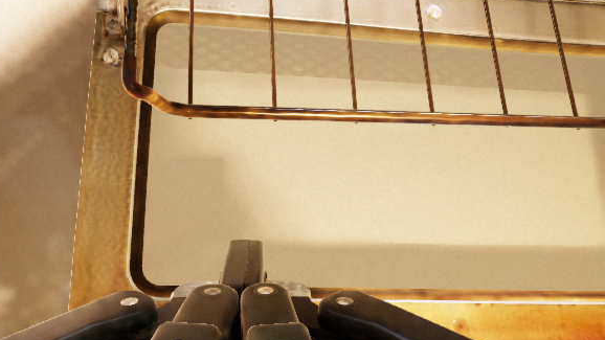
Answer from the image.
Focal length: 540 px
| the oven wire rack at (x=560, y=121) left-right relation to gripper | right |
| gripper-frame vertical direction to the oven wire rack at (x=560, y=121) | up |
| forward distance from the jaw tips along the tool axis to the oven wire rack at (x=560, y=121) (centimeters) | 2.0 |
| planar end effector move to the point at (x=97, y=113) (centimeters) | left 7.2, up 4.0 |
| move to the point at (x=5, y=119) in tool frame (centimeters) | left 14.7, up 2.8, forward 15.0 |
